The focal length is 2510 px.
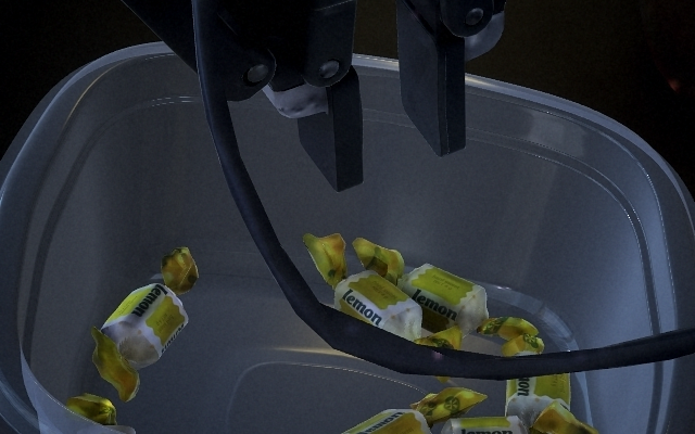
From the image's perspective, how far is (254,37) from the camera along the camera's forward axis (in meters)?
0.54

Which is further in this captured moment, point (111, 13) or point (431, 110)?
point (111, 13)

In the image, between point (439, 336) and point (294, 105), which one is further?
point (439, 336)

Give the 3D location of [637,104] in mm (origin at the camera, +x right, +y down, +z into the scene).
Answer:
(88, -34, 761)

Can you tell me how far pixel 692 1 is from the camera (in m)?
0.72

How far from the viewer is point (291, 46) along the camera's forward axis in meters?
0.55

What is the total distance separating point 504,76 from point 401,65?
17.6 centimetres

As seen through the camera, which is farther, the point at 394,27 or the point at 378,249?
the point at 394,27

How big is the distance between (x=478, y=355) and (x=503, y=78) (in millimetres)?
379

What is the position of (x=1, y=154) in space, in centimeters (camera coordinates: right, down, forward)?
(-9.6, -1.7, 69.8)

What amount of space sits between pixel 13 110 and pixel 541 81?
0.16 meters

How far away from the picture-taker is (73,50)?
74.5 cm

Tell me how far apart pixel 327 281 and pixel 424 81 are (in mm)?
90

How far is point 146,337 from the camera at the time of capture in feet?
2.03

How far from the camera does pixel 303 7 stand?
53.5cm

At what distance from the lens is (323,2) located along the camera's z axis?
20.77 inches

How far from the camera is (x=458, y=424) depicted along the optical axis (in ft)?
1.99
